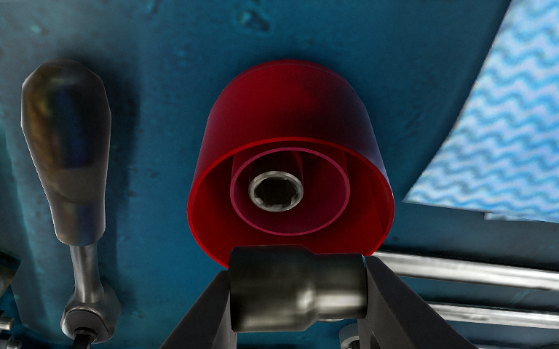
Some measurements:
Along the hand's own axes, what displacement gets it to the silver ring wrench near (512,315)?
A: 0.107 m to the right / 0.105 m down / 0.088 m forward B: 0.107 m to the left / 0.105 m down / 0.088 m forward C: 0.107 m to the right / 0.105 m up / 0.088 m forward D: 0.107 m to the left / 0.105 m up / 0.088 m forward
A
Determine whether the gripper is lined up with the dark handled ratchet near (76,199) to a tolerance of 0.03 m.
A: Yes B: No
B
State whether the silver combination wrench near (451,269) appears left or right of the gripper.
A: right B: left
A
